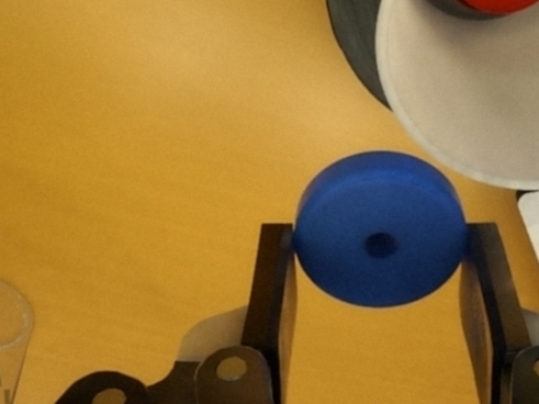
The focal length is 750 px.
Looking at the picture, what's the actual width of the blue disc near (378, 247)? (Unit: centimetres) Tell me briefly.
The physical width of the blue disc near (378, 247) comes out to 3.6 centimetres.

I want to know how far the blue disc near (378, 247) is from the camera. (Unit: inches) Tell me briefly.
In camera coordinates, the blue disc near (378, 247) has a depth of 6.5 inches.

